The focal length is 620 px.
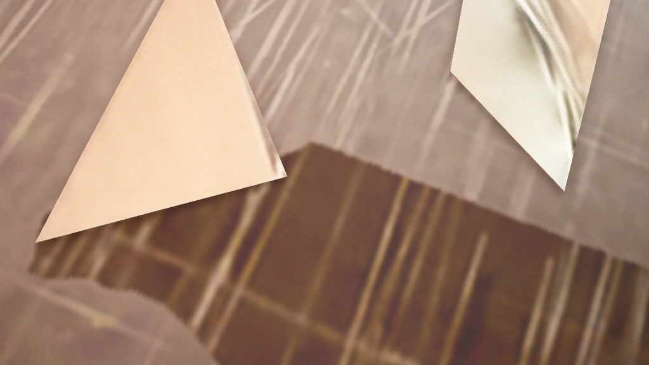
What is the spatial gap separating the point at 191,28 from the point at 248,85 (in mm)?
51

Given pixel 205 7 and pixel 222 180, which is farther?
pixel 205 7

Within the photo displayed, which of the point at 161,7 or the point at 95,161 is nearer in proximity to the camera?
the point at 95,161

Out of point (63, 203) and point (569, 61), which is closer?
point (63, 203)

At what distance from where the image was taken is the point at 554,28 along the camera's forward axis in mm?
395

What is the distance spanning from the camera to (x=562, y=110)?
375mm

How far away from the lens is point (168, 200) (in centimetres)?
33.3

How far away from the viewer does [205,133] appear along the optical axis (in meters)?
0.348

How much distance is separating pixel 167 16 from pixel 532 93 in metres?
0.225

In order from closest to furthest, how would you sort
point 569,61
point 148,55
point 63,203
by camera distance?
point 63,203, point 148,55, point 569,61

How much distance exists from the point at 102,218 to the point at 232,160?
75mm

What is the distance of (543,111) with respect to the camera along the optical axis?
373 mm

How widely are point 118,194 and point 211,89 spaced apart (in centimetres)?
8.0

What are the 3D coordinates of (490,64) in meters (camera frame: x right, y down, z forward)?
(0.102, -0.072, 0.381)

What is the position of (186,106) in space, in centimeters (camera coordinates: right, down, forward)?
(-7.9, -4.3, 35.3)

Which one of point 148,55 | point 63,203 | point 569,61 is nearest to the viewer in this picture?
point 63,203

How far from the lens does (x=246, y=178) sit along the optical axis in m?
0.341

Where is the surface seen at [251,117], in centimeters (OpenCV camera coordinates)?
(-4.2, -3.7, 35.4)

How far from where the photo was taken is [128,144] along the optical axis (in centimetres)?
34.1

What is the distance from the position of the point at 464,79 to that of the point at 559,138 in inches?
2.59

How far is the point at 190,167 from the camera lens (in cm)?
34.0

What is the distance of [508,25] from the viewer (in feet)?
1.287

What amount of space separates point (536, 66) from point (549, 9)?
1.77 inches
